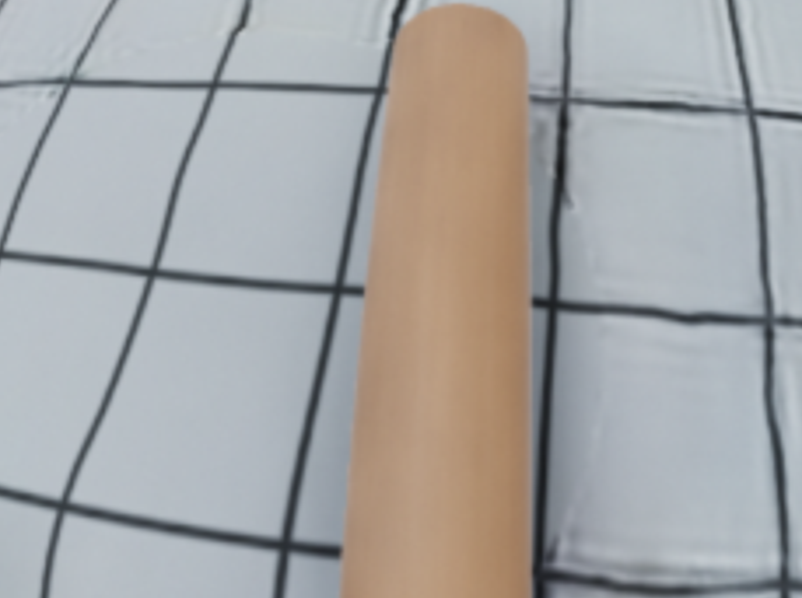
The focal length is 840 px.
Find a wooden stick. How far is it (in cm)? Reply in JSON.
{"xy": [450, 578], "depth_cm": 9.7}
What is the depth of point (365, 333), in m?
0.122
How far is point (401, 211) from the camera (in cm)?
12.8
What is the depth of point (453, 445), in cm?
10.7
